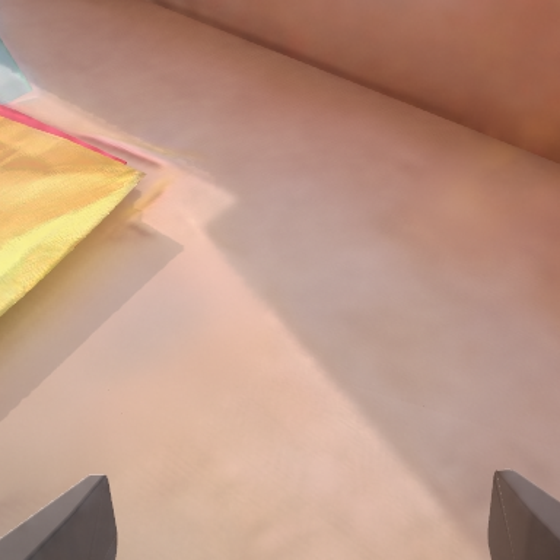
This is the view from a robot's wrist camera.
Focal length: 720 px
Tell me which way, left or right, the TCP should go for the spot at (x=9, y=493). Left
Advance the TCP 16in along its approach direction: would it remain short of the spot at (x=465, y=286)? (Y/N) N
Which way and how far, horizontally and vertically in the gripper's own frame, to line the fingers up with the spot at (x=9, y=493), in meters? Left: 0.096m, down: 0.088m
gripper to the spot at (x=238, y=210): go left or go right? Left
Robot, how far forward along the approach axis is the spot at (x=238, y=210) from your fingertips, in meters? Around 0.255m
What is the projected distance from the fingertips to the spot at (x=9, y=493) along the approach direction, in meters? Around 0.100m
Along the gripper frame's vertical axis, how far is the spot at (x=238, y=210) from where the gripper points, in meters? Down: 0.040m
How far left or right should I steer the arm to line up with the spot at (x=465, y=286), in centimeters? Right: 7.7cm
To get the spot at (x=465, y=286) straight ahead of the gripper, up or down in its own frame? Down
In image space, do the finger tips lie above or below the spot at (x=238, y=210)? Below
